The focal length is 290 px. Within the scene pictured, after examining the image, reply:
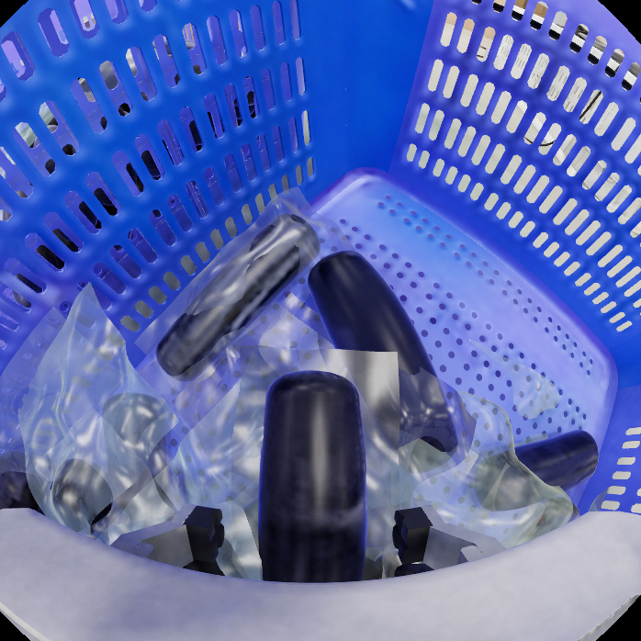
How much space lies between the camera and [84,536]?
0.047 m

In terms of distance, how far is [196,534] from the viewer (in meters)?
0.078

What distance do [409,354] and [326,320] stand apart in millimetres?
53

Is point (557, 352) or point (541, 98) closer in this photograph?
point (541, 98)

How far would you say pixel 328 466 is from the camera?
0.329ft

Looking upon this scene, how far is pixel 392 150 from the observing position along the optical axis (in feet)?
0.772

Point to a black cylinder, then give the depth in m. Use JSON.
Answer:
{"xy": [352, 302], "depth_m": 0.162}

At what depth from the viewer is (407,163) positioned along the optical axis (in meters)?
0.236

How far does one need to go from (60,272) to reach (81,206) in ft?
0.342

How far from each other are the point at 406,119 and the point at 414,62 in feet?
0.175

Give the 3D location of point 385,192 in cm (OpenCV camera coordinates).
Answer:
(6.2, -12.2, 25.9)

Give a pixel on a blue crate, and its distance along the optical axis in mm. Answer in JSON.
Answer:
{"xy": [438, 228], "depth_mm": 244}

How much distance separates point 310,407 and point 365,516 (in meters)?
0.055

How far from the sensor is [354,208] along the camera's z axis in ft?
0.817

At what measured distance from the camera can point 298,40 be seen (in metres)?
0.118

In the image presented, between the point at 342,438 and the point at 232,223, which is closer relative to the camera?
the point at 342,438

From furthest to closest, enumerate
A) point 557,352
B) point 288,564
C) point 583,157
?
1. point 583,157
2. point 557,352
3. point 288,564

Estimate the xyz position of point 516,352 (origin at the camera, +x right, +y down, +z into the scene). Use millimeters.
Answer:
(159, 26, 202)

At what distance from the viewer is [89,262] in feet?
0.374
